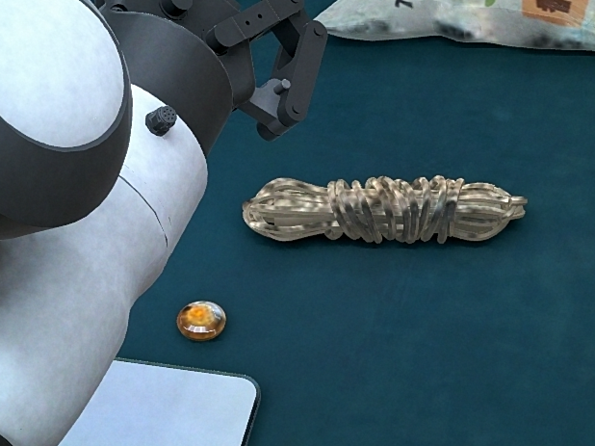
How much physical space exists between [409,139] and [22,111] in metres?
0.708

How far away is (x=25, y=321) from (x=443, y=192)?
0.566 m

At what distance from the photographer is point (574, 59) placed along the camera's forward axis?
4.892 feet

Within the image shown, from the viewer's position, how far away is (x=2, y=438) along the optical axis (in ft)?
2.732

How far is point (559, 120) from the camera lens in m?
1.452

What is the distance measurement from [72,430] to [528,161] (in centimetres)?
35.4

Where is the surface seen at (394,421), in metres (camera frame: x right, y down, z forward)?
(0.057, 0.117, 1.291)

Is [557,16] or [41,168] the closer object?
[41,168]

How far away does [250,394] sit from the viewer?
1302 mm

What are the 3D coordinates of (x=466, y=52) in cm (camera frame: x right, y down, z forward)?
(11.6, -11.7, 150.0)

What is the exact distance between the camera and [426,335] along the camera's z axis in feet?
4.376

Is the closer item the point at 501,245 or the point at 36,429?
the point at 36,429

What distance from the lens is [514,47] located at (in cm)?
150.1

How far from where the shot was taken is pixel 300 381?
51.73 inches

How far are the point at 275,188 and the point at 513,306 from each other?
0.169m

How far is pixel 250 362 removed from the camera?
1.325 m

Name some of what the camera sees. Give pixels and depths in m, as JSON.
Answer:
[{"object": "glossy amber-brown disc", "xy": [202, 319], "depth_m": 1.338}]

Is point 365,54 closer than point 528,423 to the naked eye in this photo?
No
